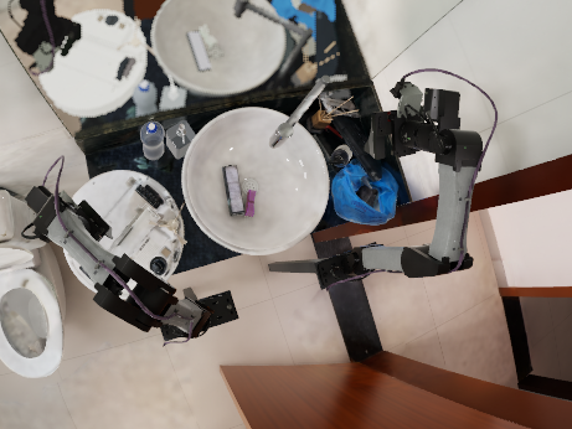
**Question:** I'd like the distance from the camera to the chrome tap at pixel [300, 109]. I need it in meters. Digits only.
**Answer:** 0.885

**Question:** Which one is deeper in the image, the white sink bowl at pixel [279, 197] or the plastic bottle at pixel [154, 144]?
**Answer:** white sink bowl

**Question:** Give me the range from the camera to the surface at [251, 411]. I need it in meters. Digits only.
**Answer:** 1.226

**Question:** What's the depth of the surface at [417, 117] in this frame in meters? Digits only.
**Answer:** 0.773

